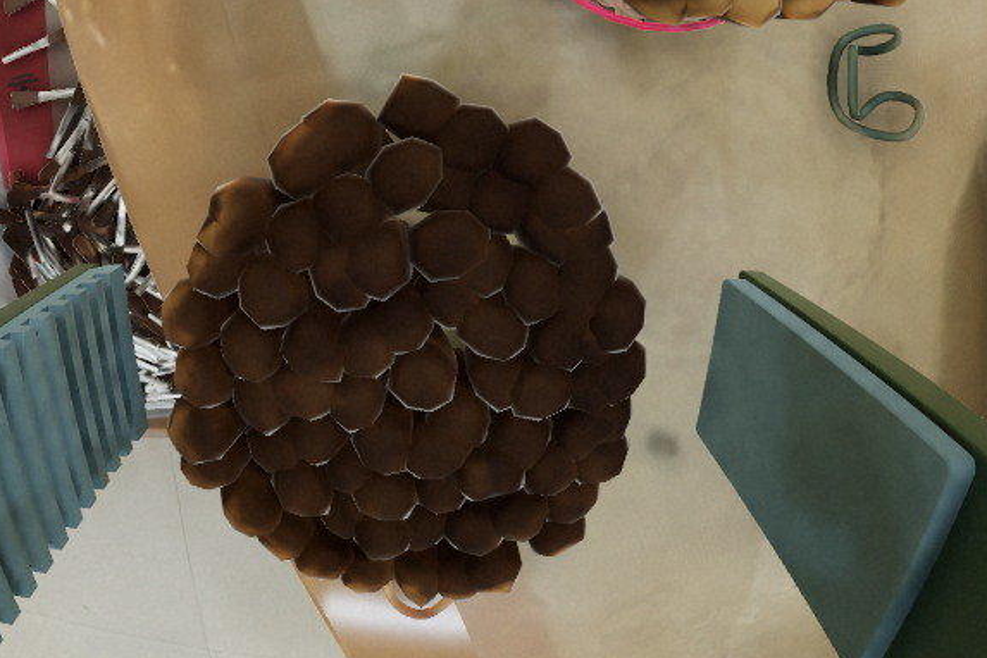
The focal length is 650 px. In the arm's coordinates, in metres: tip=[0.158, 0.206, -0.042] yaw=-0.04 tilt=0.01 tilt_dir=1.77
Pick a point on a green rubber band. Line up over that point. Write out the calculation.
Green rubber band: at (841, 43)
Spot straight below the gripper: (419, 312)
Gap right in the picture ~ 0.088 m
Gap up in the picture ~ 0.051 m
Picture right, in the arm's axes = (cos(yaw), sin(yaw)) = (cos(-0.04), sin(-0.04)) = (0.999, -0.040)
Picture up, in the arm's axes = (-sin(yaw), cos(yaw)) = (0.040, 0.999)
Move = gap right * picture right + gap up * picture up = 0.088 * (0.999, -0.040) + 0.051 * (0.040, 0.999) = (0.090, 0.047) m
New position = tip + move = (0.158, 0.206) + (0.090, 0.047) = (0.248, 0.253) m
Distance to move = sqrt(0.090**2 + 0.047**2) = 0.102 m
Already lined up (within 0.02 m)? 0.102 >= 0.02, so no
